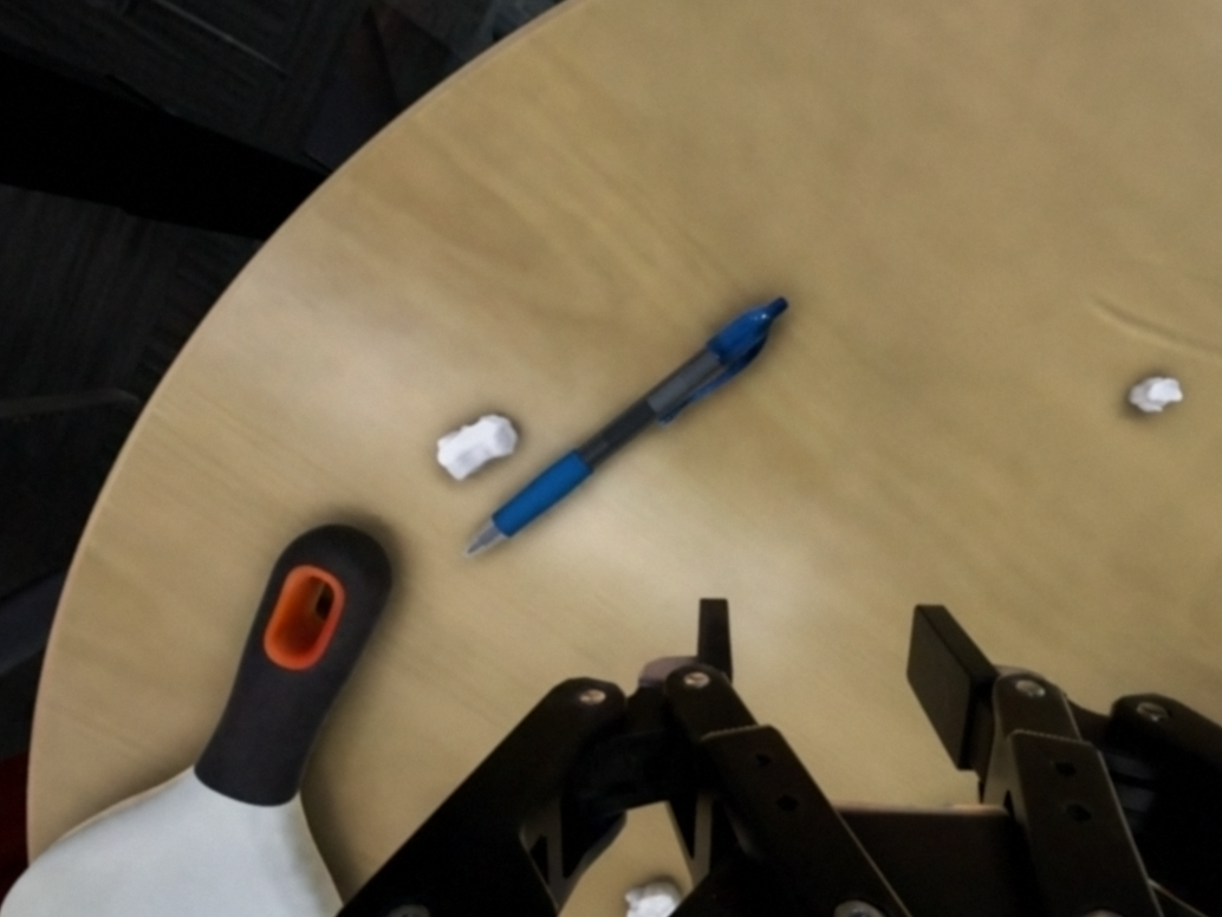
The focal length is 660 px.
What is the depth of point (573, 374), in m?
0.229
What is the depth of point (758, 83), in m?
0.206
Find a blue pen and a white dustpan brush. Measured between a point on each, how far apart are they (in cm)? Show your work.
Blue pen: at (689, 379), depth ≈ 21.9 cm
White dustpan brush: at (234, 909), depth ≈ 24.9 cm
Gap across the image ≈ 26.0 cm
Depth gap = 24.9 − 21.9 = 3.0 cm
Distance = √(gap across the image² + depth gap²) = √(26.0² + 3.0²) = 26.2 cm
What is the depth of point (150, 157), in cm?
43.2
